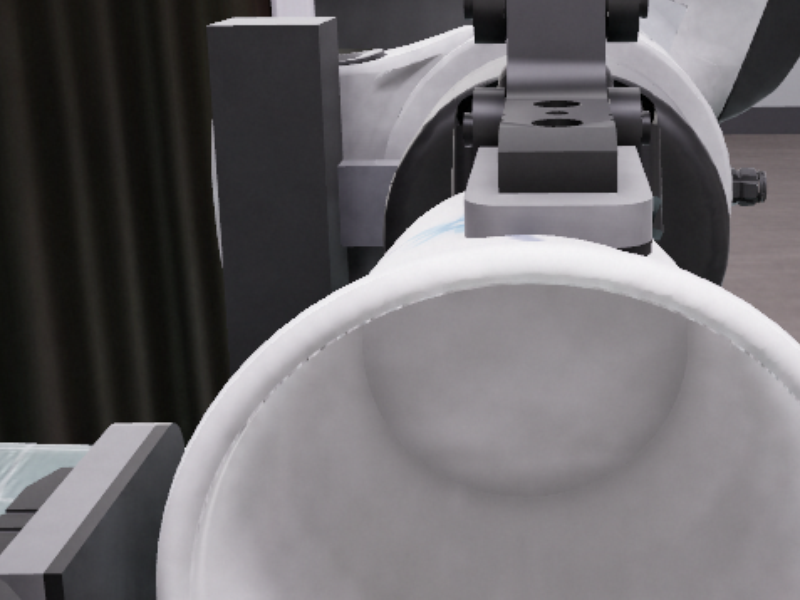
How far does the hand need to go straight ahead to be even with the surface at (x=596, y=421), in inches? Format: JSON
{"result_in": 2.0}
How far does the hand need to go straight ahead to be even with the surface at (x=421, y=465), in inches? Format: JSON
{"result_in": 1.9}
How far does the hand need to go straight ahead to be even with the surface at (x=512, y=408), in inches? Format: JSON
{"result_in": 2.0}
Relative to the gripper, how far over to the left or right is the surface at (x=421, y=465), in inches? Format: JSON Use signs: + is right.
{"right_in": -0.8}
